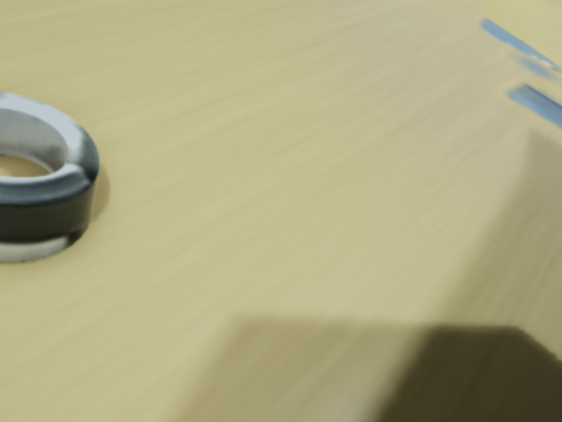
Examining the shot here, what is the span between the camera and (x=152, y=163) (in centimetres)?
19.9

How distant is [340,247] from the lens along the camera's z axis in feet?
0.663

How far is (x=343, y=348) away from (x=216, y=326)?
0.041 meters

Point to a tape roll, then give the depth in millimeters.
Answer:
(50, 224), 144 millimeters

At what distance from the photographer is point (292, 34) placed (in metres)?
0.326

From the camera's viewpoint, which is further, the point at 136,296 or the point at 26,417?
the point at 136,296

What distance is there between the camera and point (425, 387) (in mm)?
169

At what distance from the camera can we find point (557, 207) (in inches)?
11.03

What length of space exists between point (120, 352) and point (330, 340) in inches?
2.61

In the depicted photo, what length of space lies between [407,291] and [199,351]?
0.085m

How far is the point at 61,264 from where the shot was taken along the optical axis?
0.497 ft

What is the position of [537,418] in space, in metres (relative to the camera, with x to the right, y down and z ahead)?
(0.080, 0.066, 0.176)

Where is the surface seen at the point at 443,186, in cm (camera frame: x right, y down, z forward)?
(7.4, -1.1, 25.9)

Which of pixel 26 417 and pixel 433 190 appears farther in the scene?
pixel 433 190

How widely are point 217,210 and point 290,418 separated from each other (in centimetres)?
8.0

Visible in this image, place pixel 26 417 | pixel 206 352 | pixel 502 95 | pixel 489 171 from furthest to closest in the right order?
pixel 502 95
pixel 489 171
pixel 206 352
pixel 26 417

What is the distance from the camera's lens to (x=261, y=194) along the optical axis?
20.8 cm

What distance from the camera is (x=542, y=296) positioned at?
0.224 metres
